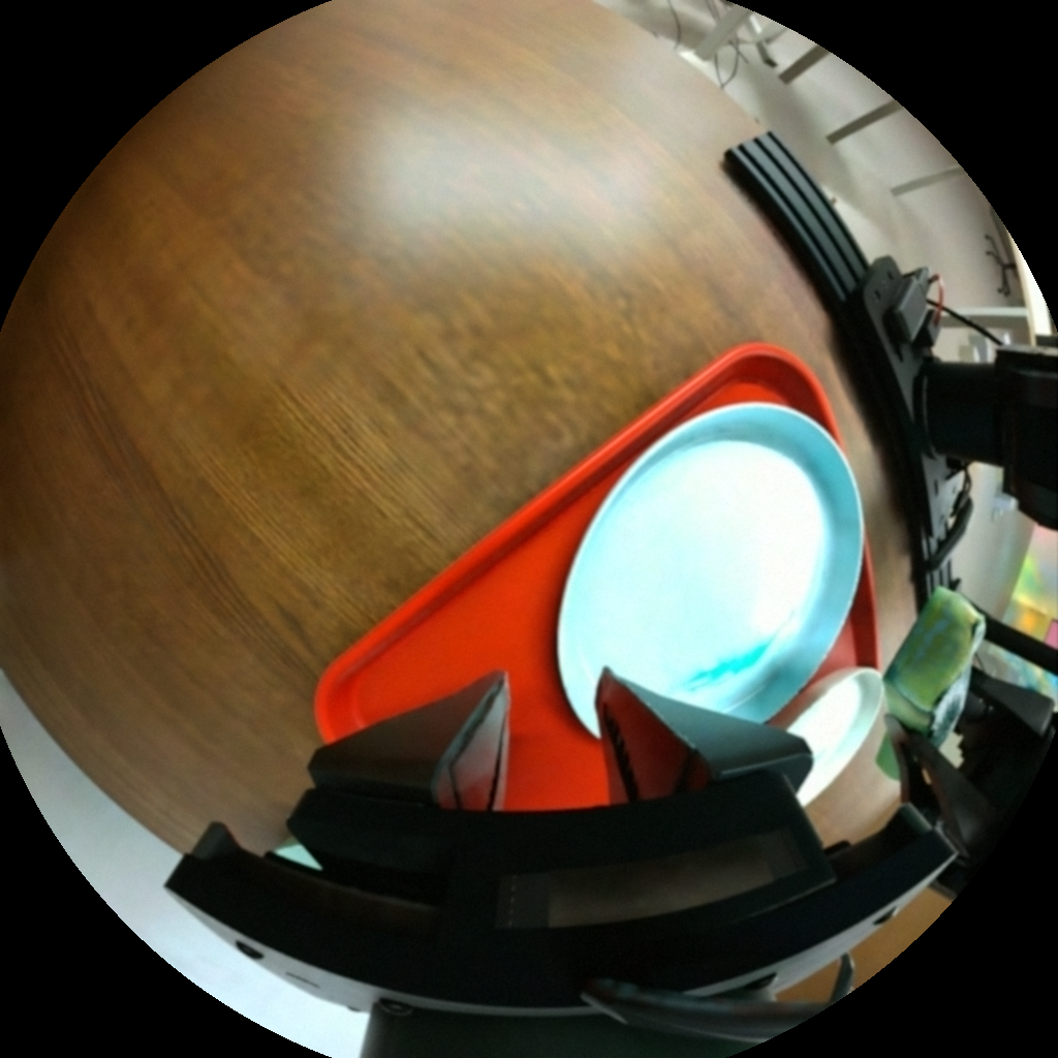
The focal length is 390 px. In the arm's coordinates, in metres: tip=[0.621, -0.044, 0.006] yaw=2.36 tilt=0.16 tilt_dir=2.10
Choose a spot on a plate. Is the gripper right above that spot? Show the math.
Plate: pixel (739, 534)
Spot straight below the gripper: (529, 619)
Error right in the image ≈ 0.101 m
Error up in the image ≈ 0.034 m
Image right, in the arm's axes = (cos(yaw), sin(yaw)) = (cos(2.36), sin(2.36)) = (-0.710, 0.704)
Image up, in the arm's axes = (-sin(yaw), cos(yaw)) = (-0.704, -0.710)
Move = error right × image right + error up × image up = 0.101 × (-0.710, 0.704) + 0.034 × (-0.704, -0.710) = (-0.096, 0.047) m
Goal = tip + move = (0.621, -0.044) + (-0.096, 0.047) = (0.525, 0.003) m
Length of the move = √((-0.096)² + 0.047²) = 0.107 m
Lined up (within 0.02 m)? 0.107 ≥ 0.02, so no
